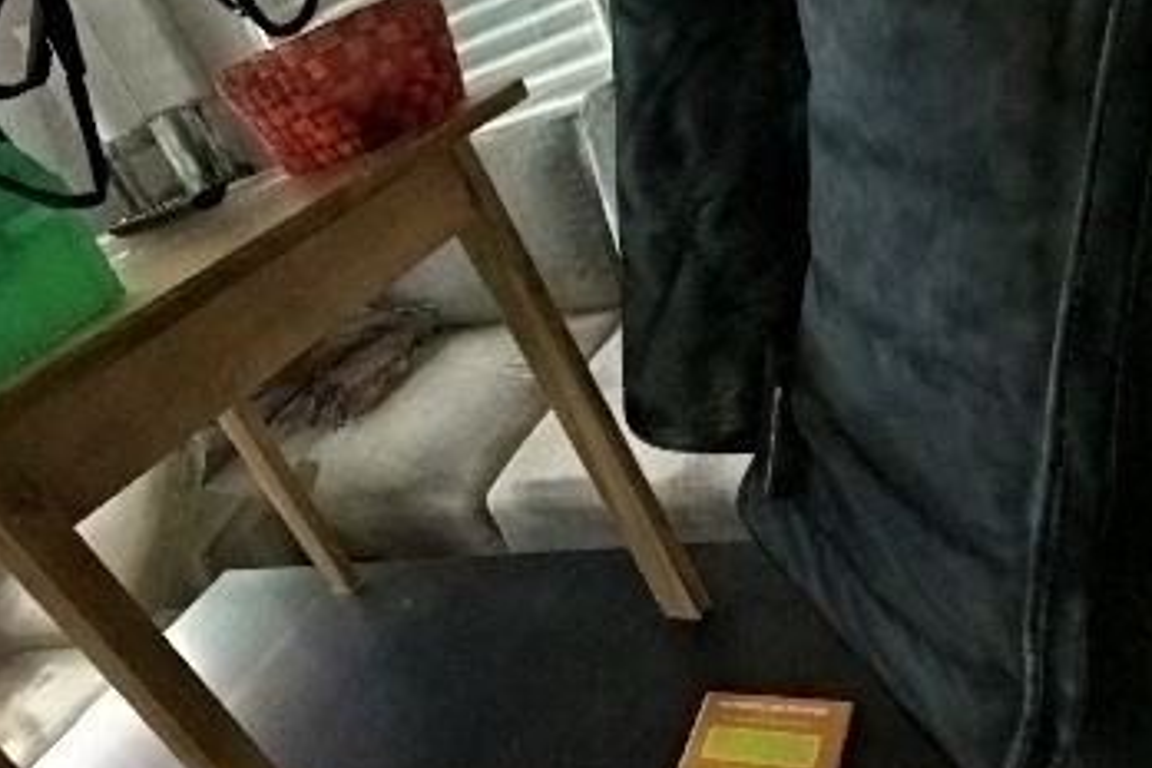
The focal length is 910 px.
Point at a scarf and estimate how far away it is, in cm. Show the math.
Location: (379, 362)
Edge pixels: (308, 423), (434, 307)
Size in pixels = sqrt((434 - 308)**2 + (423 - 307)**2) = 171 px
True size ~ 37.0 cm
Distance from the camera = focal length * true size / size in pixels = 910 * 37.0 / 171 = 196.9 cm
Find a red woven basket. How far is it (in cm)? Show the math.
Location: (379, 81)
Edge pixels: (254, 128), (452, 42)
Size in pixels = sqrt((452 - 254)**2 + (128 - 42)**2) = 216 px
True size ~ 16.5 cm
Distance from the camera = focal length * true size / size in pixels = 910 * 16.5 / 216 = 69.5 cm
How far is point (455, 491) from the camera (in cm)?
148.2
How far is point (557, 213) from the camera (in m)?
1.74
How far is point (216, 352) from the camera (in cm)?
54.0
